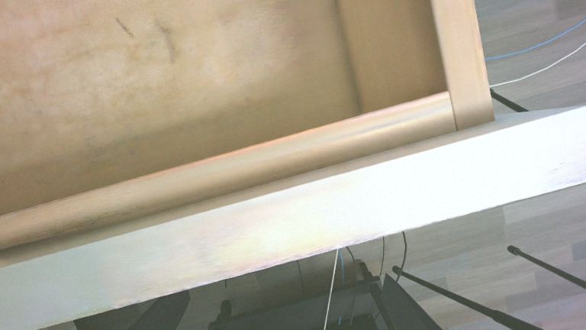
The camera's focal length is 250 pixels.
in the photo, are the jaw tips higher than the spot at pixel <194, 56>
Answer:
no
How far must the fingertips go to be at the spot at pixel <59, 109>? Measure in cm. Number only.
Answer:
18.3
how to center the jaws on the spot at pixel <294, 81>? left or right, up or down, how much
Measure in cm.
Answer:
right: 0.4 and up: 7.9
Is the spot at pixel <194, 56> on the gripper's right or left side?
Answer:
left
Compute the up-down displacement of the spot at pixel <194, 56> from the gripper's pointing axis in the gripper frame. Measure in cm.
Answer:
up: 9.4
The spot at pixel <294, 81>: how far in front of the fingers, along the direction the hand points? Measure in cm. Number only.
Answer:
9.2
